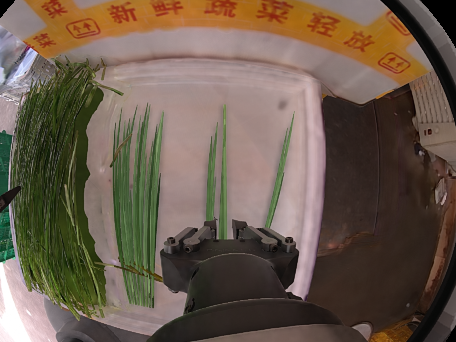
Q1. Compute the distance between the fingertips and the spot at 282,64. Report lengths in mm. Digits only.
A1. 234

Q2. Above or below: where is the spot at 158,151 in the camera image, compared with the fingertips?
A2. above

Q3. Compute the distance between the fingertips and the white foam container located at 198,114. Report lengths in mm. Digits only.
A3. 152

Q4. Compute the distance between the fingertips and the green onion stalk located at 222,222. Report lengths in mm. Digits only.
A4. 26

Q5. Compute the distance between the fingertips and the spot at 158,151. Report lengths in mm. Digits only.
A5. 132

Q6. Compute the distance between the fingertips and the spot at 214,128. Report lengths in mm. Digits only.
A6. 128

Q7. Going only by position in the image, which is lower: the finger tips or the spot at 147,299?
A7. the spot at 147,299

